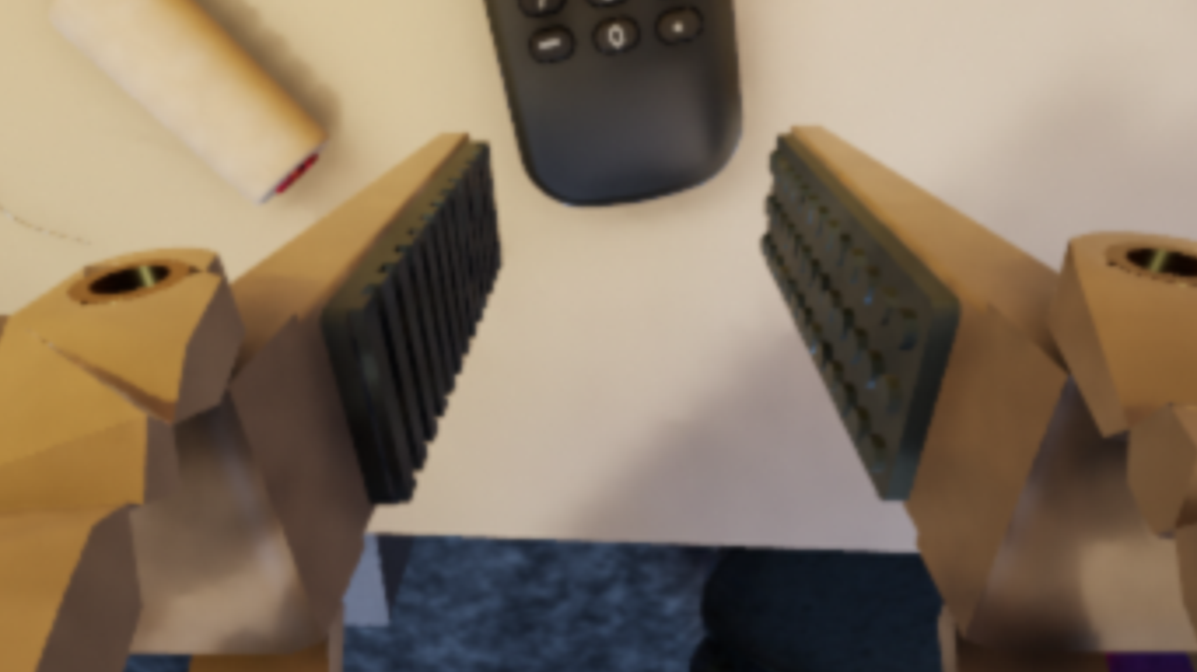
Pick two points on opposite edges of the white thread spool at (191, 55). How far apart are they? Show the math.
Actual size ~ 2.4 cm
Opposite edges: (143, 104), (220, 28)
Apparent size = sqrt((220 - 143)**2 + (104 - 28)**2) = 108 px
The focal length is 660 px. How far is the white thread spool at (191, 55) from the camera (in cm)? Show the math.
Depth = focal length * actual size / apparent size = 660 * 2.4 / 108 = 14.7 cm
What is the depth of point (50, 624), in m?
0.018
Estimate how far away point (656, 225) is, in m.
0.186
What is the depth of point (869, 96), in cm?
17.0
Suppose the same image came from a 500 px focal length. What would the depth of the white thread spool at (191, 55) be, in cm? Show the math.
Depth = focal length * actual size / apparent size = 500 * 2.4 / 108 = 11.1 cm
